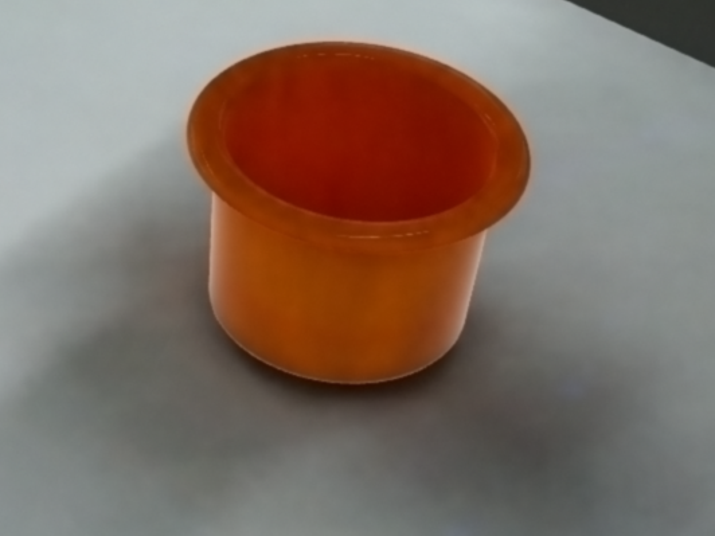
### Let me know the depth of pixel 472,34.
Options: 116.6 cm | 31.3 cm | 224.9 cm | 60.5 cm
60.5 cm

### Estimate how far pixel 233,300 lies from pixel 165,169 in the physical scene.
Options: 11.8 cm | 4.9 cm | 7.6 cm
4.9 cm

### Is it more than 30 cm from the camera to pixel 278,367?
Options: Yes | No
Yes

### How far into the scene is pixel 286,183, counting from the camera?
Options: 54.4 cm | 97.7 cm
54.4 cm

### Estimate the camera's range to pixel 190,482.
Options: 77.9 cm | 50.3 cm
50.3 cm

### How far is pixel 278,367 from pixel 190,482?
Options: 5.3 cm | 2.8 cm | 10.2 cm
2.8 cm

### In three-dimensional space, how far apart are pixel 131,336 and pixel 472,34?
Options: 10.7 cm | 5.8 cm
10.7 cm

